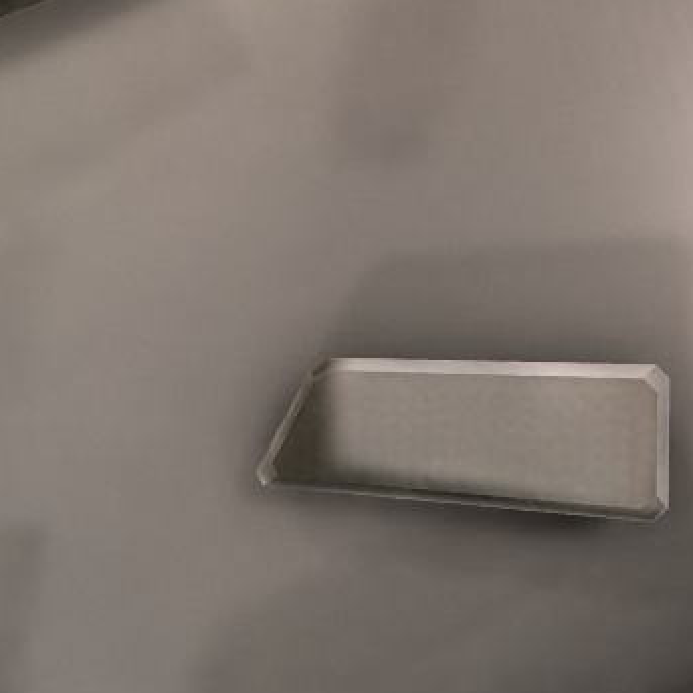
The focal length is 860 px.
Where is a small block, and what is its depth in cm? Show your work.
Location: (413, 423)
Edges: (289, 408), (668, 444)
Span in pixels = √((668 - 289)² + (444 - 408)²) = 381 px
Real span ≈ 5.5 cm
Distance from the camera = focal length · real span / span in pixels = 860 · 5.5 / 381 = 12.4 cm
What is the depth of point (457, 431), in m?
0.124
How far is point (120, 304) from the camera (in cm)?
13.9
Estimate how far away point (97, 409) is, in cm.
13.7
